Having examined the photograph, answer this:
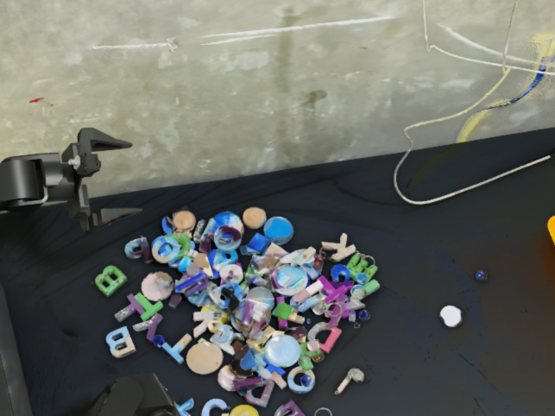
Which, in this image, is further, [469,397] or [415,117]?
[415,117]

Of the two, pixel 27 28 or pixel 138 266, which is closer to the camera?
pixel 27 28

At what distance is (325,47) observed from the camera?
2112 mm

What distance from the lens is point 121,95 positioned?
2137 millimetres

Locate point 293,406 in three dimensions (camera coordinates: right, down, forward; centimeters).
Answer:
(2.5, 31.5, 217.3)

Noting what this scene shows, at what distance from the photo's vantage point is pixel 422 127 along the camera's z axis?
2.346 meters

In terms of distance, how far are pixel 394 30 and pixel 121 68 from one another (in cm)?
41.8

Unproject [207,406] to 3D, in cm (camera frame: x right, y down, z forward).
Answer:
(-11.1, 31.6, 217.8)

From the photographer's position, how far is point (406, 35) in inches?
83.27

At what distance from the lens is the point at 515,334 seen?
7.284 feet

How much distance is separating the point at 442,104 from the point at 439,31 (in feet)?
0.673

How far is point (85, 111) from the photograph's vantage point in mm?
2163

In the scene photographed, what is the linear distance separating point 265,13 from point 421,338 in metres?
0.592

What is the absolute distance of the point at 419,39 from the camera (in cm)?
212.8

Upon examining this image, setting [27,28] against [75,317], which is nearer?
[27,28]

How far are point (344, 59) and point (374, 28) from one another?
3.23 inches

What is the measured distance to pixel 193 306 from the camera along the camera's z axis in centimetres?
227.5
